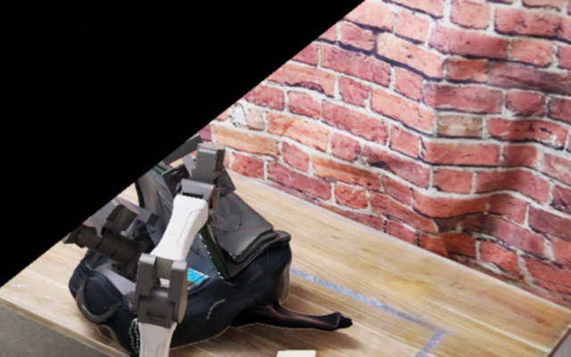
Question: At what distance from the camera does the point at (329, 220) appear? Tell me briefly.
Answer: About 4.63 metres from the camera.

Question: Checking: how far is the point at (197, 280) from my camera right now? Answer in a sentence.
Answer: I'd estimate 4.26 metres.

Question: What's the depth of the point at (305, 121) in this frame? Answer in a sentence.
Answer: It's roughly 4.60 metres from the lens.

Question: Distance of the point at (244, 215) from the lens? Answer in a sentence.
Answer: I'd say 4.29 metres.

